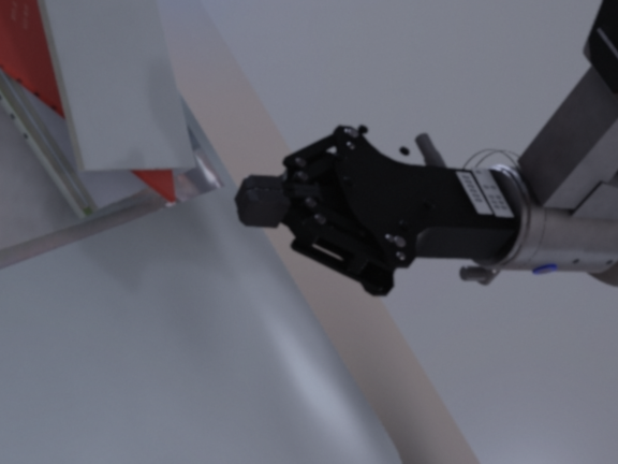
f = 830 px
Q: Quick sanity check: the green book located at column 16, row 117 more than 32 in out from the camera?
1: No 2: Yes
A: 1
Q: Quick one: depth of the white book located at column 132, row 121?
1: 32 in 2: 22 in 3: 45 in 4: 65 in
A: 2
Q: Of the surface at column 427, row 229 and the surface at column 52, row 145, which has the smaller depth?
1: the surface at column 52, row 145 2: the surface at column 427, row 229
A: 2
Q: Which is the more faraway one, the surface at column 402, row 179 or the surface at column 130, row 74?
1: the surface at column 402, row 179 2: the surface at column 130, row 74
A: 2
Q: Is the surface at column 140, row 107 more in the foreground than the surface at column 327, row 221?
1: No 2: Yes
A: 1
